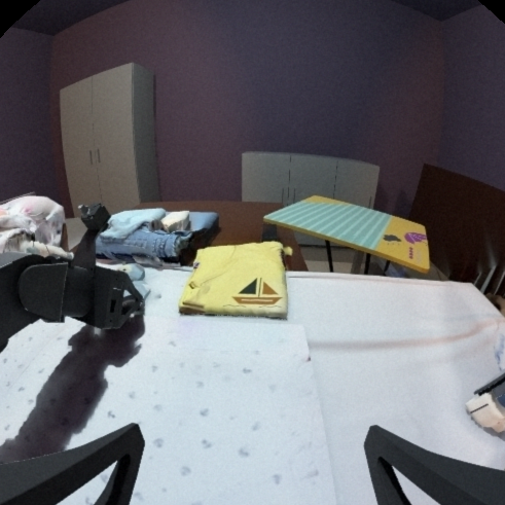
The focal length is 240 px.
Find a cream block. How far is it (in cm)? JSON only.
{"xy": [169, 221], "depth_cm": 45.7}
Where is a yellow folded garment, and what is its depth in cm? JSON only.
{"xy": [216, 278], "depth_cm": 36.8}
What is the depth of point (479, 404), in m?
0.151
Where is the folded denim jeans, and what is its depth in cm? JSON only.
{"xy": [178, 249], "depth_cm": 41.2}
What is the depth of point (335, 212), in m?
0.752
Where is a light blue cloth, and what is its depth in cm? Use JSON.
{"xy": [122, 223], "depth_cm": 41.2}
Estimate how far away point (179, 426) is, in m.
0.180
